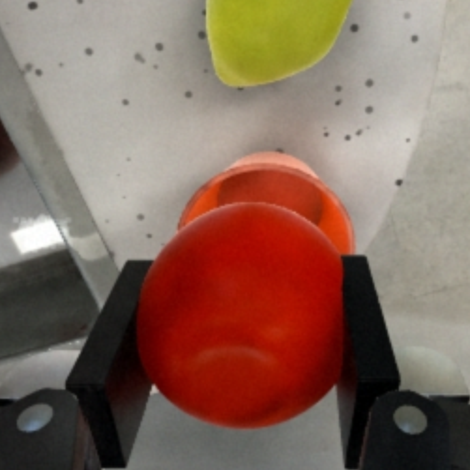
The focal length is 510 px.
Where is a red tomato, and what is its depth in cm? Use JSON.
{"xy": [279, 317], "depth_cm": 8.5}
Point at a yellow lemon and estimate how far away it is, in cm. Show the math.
Location: (285, 12)
Edge pixels: (206, 12), (348, 12)
Apparent size = 348 - 206 = 142 px
Physical size ~ 4.2 cm
Depth = focal length * physical size / apparent size = 510 * 4.2 / 142 = 15.1 cm
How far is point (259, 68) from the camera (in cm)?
14.9
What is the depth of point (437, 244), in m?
0.84
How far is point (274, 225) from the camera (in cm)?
9.7
